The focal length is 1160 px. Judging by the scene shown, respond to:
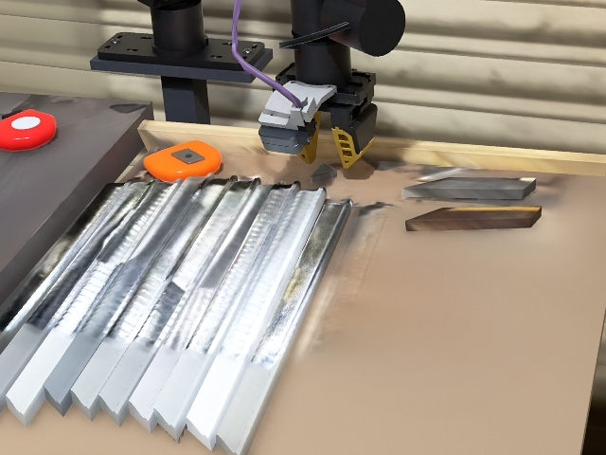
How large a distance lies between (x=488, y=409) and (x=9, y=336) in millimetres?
411

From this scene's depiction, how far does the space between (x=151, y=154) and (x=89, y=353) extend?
352 mm

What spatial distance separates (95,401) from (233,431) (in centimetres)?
11.9

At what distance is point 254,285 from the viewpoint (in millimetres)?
1037

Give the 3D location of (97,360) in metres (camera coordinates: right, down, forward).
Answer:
(-0.169, 0.109, 0.957)

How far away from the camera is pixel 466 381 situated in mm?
933

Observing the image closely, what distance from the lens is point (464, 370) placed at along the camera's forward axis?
94.6 centimetres

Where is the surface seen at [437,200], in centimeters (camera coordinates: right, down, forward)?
(13.8, -2.8, 118.9)

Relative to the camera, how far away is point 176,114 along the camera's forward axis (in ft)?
4.754

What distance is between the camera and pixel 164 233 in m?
1.136

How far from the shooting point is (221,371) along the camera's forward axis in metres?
0.936

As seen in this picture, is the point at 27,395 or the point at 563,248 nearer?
the point at 27,395

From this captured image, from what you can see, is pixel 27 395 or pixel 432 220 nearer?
pixel 27 395

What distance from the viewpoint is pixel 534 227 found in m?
1.135

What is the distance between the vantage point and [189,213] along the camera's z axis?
116.0cm

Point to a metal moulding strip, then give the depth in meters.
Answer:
(99, 281), 1.065 meters

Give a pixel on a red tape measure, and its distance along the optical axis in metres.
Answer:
(12, 132), 1.251 metres

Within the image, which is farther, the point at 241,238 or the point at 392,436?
the point at 241,238

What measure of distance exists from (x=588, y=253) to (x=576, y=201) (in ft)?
0.327
